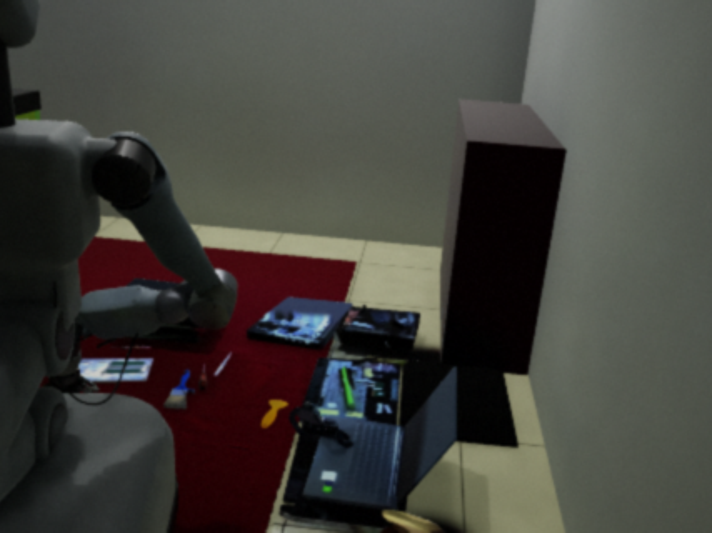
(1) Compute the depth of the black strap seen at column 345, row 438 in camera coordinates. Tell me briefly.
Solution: It's about 1.68 meters away.
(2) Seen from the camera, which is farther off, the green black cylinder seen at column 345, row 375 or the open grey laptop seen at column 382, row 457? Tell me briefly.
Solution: The more distant is the green black cylinder.
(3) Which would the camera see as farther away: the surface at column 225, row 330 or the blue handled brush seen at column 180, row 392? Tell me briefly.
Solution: The surface at column 225, row 330 is further.
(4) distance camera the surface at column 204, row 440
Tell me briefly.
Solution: 1.71 meters from the camera.
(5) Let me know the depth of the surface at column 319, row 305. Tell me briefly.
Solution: The camera is 2.40 meters from the surface at column 319, row 305.
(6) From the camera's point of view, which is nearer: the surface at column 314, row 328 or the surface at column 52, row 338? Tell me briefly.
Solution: It looks like the surface at column 52, row 338 is nearer.
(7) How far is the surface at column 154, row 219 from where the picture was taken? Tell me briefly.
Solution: 1.26 meters or so.
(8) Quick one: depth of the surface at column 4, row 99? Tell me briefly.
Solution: I'd estimate 1.16 meters.
